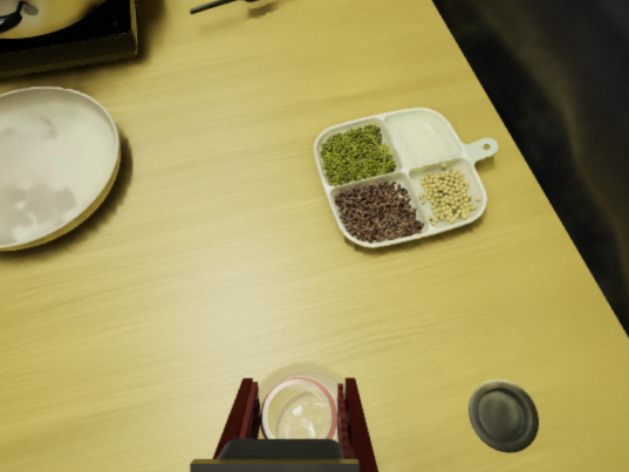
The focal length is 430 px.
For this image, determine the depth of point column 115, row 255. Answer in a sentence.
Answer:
Point column 115, row 255 lies at roughly 17.7 inches from the camera.
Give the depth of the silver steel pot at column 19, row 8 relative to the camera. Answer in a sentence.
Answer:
In camera coordinates, the silver steel pot at column 19, row 8 has a depth of 17.2 inches.
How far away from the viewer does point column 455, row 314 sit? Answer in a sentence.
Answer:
In this image, the depth of point column 455, row 314 is roughly 16.5 inches.
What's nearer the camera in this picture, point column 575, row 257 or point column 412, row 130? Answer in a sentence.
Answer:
Looking at point column 575, row 257 and point column 412, row 130, the camera sits closer to point column 575, row 257.
